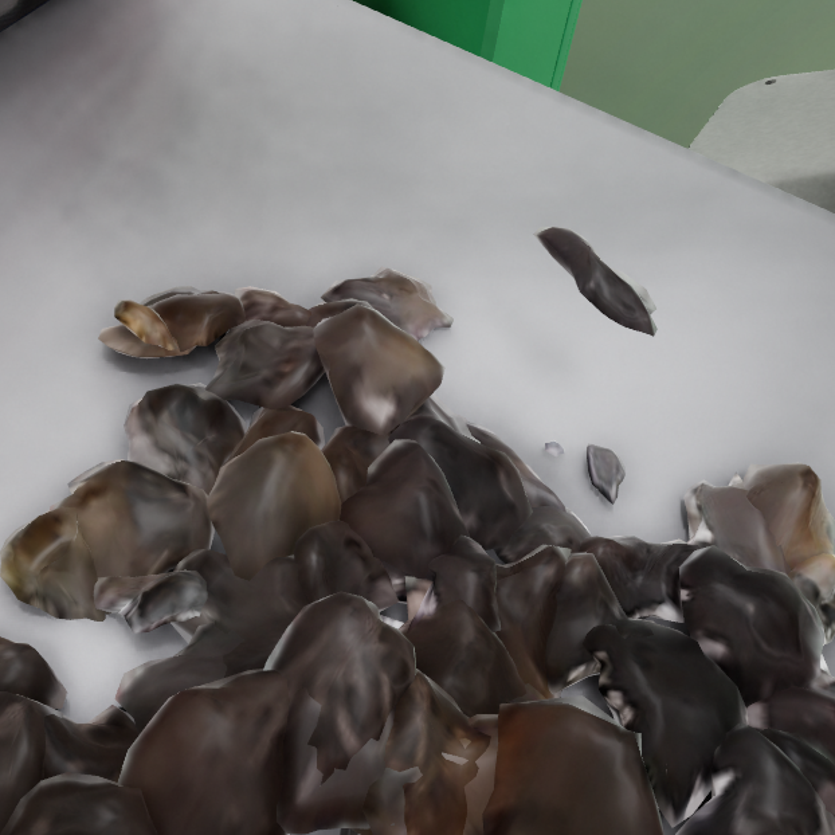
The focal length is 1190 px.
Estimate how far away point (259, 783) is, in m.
0.25
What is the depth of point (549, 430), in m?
0.34
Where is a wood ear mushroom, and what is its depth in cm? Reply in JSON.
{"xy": [238, 755], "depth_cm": 24.7}
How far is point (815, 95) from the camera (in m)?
1.11
